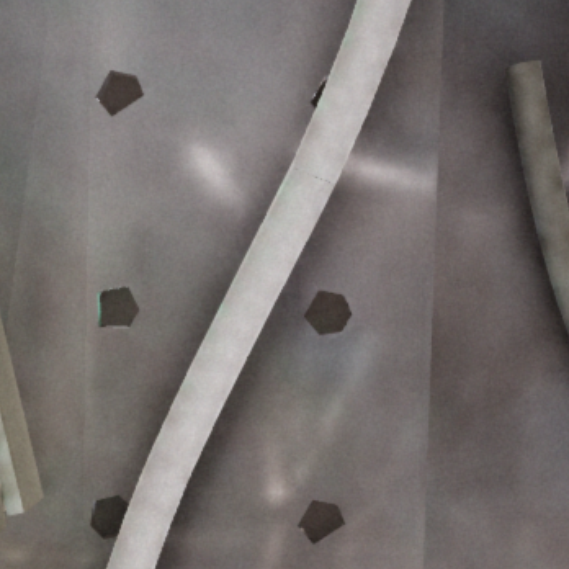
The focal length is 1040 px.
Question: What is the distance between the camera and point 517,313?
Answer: Close to 13.7 cm.

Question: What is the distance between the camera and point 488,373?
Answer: Close to 13.7 cm.

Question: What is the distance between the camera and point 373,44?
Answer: Close to 10.1 cm.

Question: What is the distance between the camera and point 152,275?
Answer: Close to 12.5 cm.

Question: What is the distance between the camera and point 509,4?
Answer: Close to 13.8 cm.

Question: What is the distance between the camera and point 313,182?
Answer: Close to 10.3 cm.

